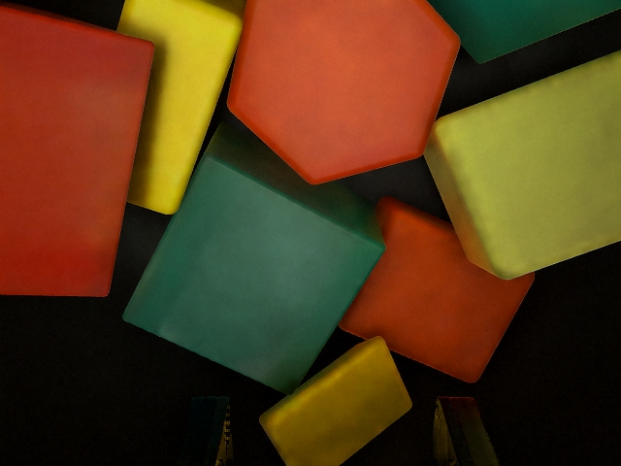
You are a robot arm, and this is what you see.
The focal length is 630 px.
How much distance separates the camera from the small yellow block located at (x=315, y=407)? 4.7 inches
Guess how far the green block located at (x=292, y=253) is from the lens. 4.7 inches
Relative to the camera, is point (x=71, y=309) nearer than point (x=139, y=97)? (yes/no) No
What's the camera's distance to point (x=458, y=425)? 4.3 inches
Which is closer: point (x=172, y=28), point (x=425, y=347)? Point (x=172, y=28)
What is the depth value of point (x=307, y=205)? 4.6 inches
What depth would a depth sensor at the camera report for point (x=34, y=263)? 3.7 inches
